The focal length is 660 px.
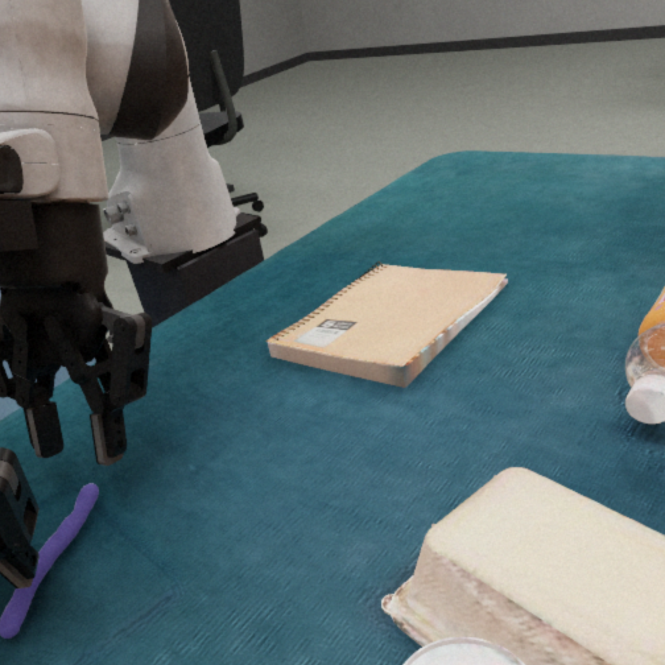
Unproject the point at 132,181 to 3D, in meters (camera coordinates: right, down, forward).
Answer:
(-0.256, -0.184, 0.892)

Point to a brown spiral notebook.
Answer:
[392, 348]

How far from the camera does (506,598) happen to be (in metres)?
0.30

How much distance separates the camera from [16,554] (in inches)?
13.74

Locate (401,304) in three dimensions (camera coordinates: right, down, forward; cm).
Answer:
(6.9, -2.2, 67.5)

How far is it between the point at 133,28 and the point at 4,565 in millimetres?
364

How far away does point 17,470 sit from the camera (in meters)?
0.32

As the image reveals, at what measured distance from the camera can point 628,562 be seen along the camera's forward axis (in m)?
0.30

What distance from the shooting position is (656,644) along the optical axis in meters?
0.26

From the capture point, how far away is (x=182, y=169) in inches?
34.78

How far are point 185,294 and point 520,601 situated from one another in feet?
2.28

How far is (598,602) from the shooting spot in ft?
0.94

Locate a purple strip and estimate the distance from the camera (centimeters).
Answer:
[19,602], 39.2 centimeters

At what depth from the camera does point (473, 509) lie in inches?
13.82

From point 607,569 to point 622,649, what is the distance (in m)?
0.04
